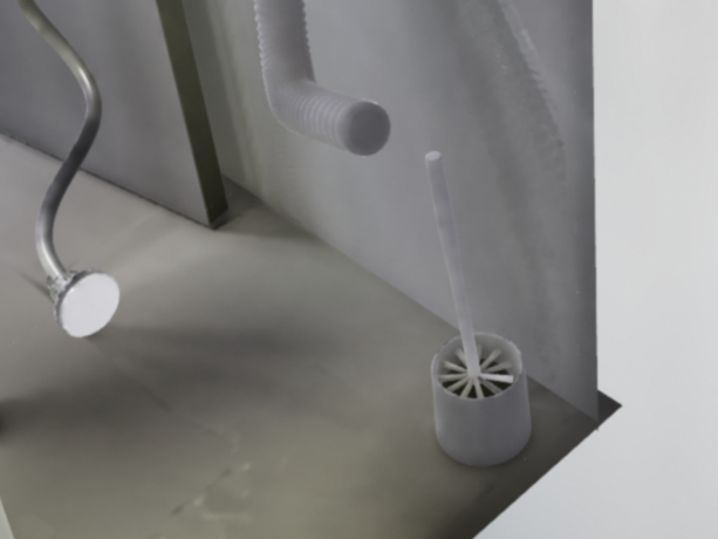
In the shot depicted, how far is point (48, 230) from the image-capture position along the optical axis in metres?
1.062

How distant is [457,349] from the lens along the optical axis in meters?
1.592

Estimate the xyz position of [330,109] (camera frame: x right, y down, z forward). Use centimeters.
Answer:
(-2.1, -11.9, 116.1)

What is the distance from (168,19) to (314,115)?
22.30 inches

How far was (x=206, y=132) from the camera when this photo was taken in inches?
71.78

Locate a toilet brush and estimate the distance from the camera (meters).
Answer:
(463, 375), 1.567 meters

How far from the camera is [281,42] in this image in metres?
1.286

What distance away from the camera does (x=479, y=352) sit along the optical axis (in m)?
1.586

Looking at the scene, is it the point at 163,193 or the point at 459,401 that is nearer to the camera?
the point at 459,401

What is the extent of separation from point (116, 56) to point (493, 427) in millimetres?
623

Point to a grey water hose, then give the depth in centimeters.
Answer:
[88,295], 102.2 centimeters

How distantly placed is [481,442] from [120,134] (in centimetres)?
62.7

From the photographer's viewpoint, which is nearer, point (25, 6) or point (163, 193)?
point (25, 6)

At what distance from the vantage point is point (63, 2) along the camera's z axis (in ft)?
5.864

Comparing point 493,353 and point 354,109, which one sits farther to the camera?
point 493,353

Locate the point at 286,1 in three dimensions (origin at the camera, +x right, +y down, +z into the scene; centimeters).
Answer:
(-6.0, -21.9, 127.5)

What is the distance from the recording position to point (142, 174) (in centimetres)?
191.8

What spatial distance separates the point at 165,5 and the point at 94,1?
0.353 feet

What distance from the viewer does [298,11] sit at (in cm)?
128.5

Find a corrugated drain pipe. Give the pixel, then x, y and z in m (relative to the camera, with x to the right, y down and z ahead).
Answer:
(284,55), at (-0.062, -0.176, 1.283)
